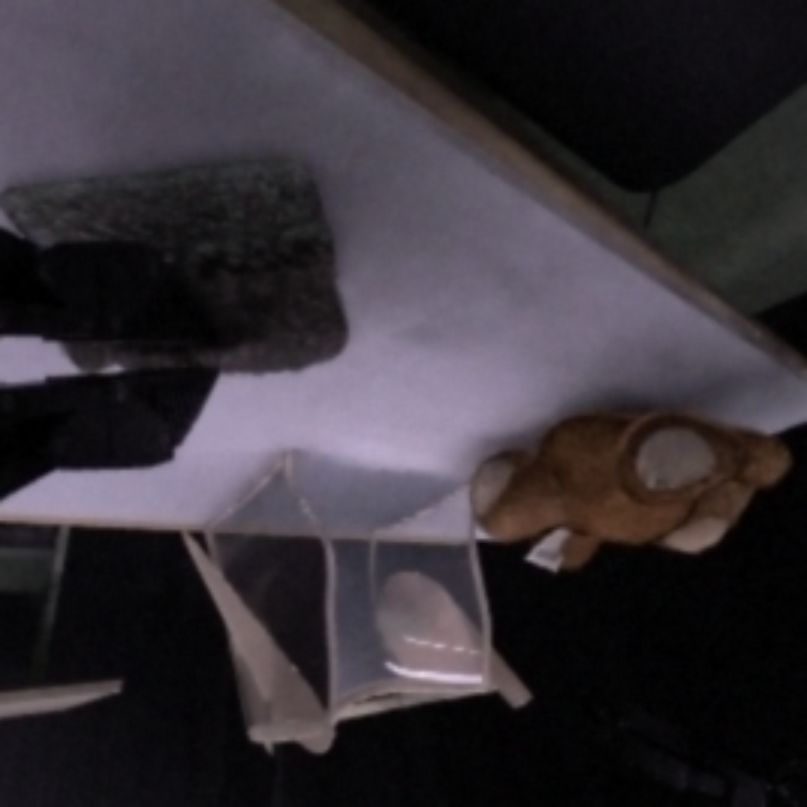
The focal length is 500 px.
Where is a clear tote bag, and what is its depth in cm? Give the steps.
Position in the image: (398, 585)
Edges: (226, 631), (476, 557)
Apparent size = √((476 − 226)² + (631 − 557)²) = 261 px
Actual size ≈ 25.3 cm
Distance = focal length × actual size ÷ apparent size = 500 × 25.3 ÷ 261 = 48.5 cm
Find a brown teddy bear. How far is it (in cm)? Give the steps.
Position in the image: (591, 480)
Edges: (621, 412), (640, 544)
Apparent size = √((640 − 621)² + (544 − 412)²) = 133 px
Actual size ≈ 11.9 cm
Distance = focal length × actual size ÷ apparent size = 500 × 11.9 ÷ 133 = 44.7 cm
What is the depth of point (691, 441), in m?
0.34
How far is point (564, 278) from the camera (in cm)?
29.9
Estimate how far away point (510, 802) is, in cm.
137.9
